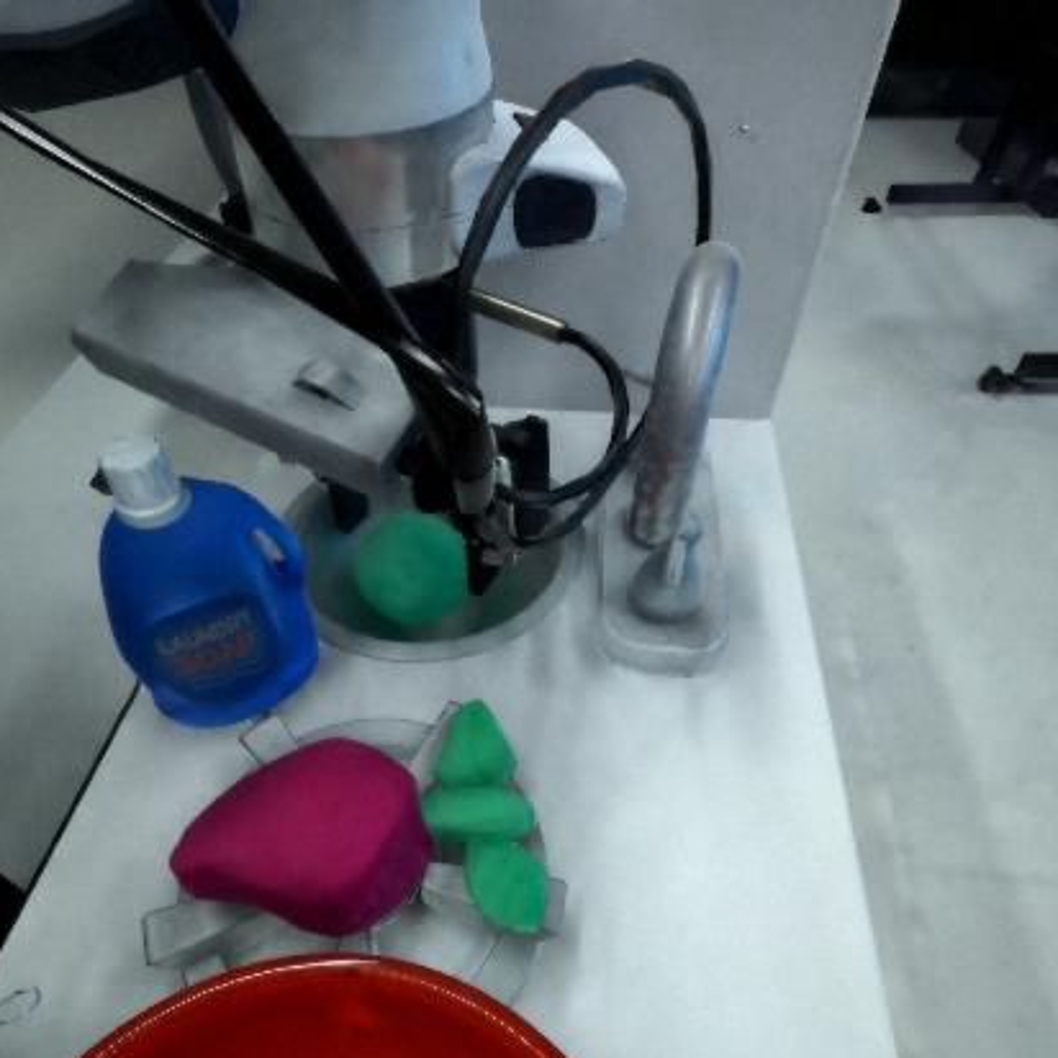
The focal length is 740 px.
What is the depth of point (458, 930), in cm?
25.3
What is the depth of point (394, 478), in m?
0.215
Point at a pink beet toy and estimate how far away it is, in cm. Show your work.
Pixel: (355, 856)
Opposite edges: (187, 825), (536, 815)
Size in the image = √((536 − 187)² + (825 − 815)²) = 349 px
Physical size ≈ 11.2 cm
Distance from the camera = focal length × physical size ÷ size in the image = 740 × 11.2 ÷ 349 = 23.7 cm
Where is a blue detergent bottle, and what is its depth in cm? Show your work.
Pixel: (175, 635)
Opposite edges: (110, 622), (302, 584)
Size in the image = √((302 − 110)² + (622 − 584)²) = 196 px
Physical size ≈ 7.2 cm
Distance from the camera = focal length × physical size ÷ size in the image = 740 × 7.2 ÷ 196 = 27.2 cm
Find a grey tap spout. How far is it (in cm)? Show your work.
Pixel: (702, 301)
Opposite edges: (649, 541), (716, 241)
Size in the image = √((716 − 649)² + (541 − 241)²) = 307 px
Physical size ≈ 9.5 cm
Distance from the camera = focal length × physical size ÷ size in the image = 740 × 9.5 ÷ 307 = 22.9 cm
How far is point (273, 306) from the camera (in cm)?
23.9
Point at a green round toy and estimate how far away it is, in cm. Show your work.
Pixel: (430, 566)
Opposite edges: (407, 511), (412, 626)
Size in the image = √((412 − 407)² + (626 − 511)²) = 115 px
Physical size ≈ 6.5 cm
Distance from the camera = focal length × physical size ÷ size in the image = 740 × 6.5 ÷ 115 = 41.8 cm
